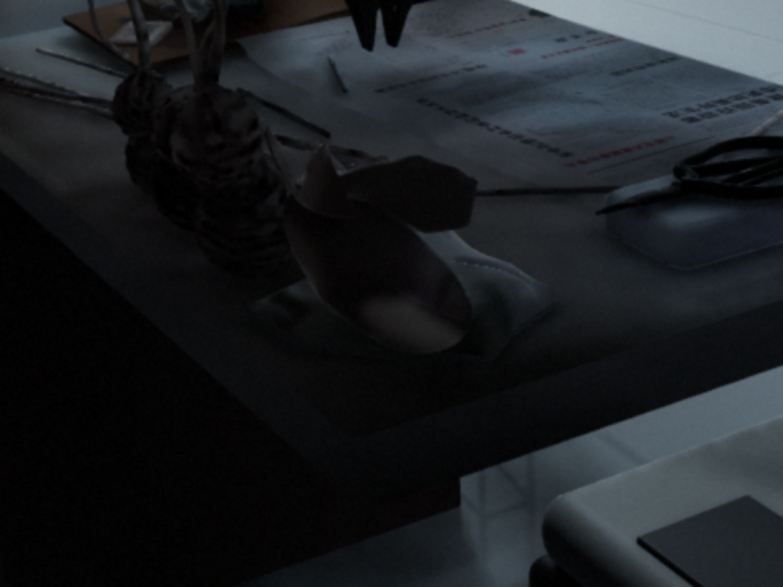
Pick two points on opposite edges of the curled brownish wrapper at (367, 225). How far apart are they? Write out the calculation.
Actual size: about 7.7 cm
Endpoints: (350, 322), (379, 162)
Size in the image = sqrt((379 - 350)^2 + (322 - 162)^2) = 163 px
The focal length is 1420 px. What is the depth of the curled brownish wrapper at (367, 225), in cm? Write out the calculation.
Depth = focal length * actual size / size in the image = 1420 * 7.7 / 163 = 67.1 cm
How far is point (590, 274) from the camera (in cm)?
79.7
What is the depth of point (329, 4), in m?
1.366
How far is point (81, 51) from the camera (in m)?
1.361
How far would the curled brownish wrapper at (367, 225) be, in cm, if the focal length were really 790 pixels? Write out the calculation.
Depth = focal length * actual size / size in the image = 790 * 7.7 / 163 = 37.3 cm
